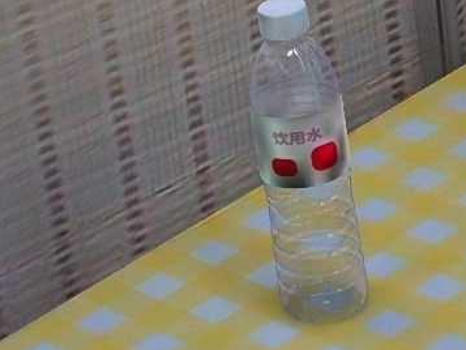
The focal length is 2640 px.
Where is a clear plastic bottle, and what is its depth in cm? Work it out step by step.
Location: (315, 274)
Edges: (263, 184), (349, 172)
Apparent span = √((349 − 263)² + (184 − 172)²) = 87 px
Actual span ≈ 5.8 cm
Distance = focal length × actual span ÷ apparent span = 2640 × 5.8 ÷ 87 = 176.0 cm
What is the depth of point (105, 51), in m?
2.01
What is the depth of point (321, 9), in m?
2.13
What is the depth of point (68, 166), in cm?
202.6
